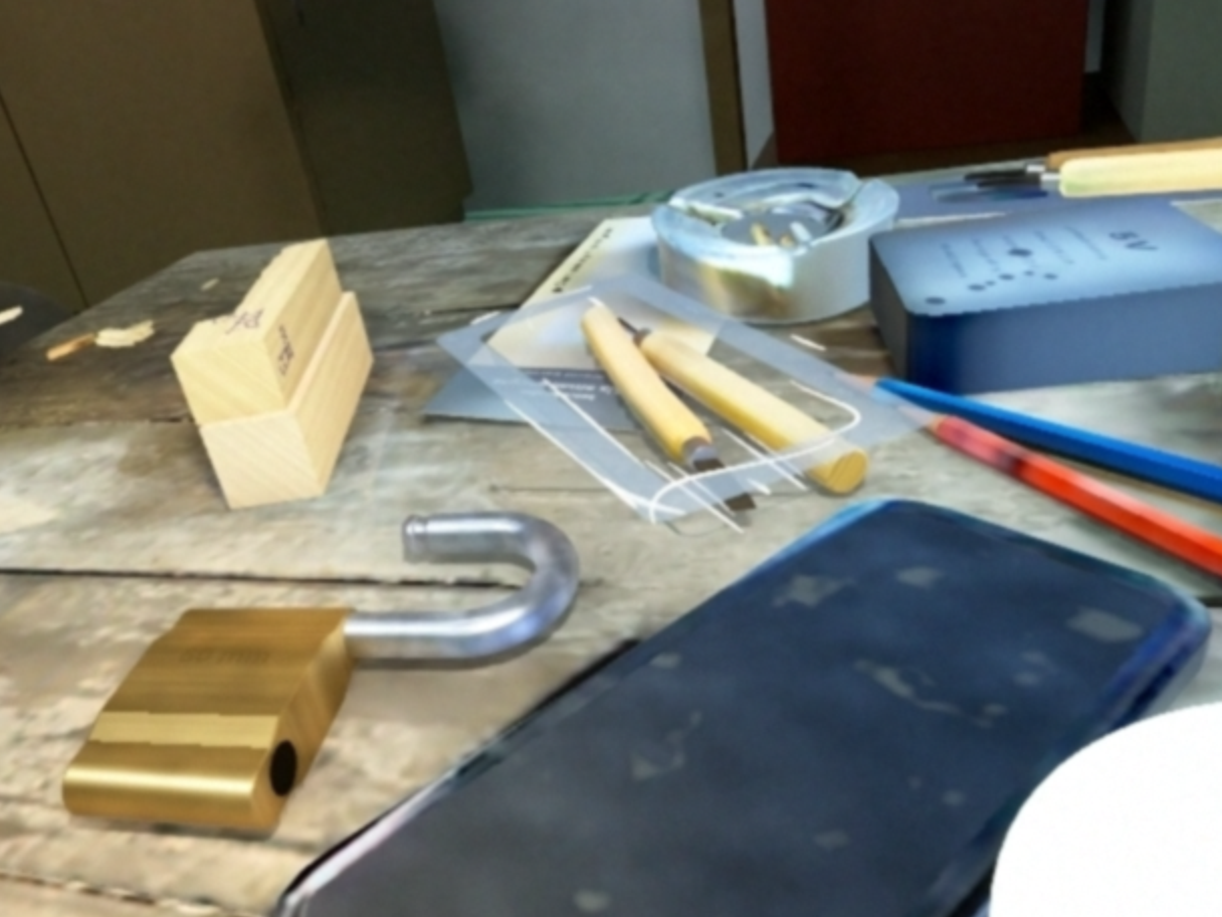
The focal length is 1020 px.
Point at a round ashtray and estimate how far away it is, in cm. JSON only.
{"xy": [778, 272], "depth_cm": 35.3}
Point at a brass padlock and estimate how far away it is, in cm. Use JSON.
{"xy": [220, 763], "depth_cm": 20.6}
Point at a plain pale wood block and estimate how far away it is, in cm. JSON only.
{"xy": [262, 473], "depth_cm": 32.6}
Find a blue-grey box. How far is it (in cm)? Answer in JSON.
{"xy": [1017, 300], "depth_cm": 28.4}
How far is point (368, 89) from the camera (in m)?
1.381
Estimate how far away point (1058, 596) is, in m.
0.205
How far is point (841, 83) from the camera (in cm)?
113.6
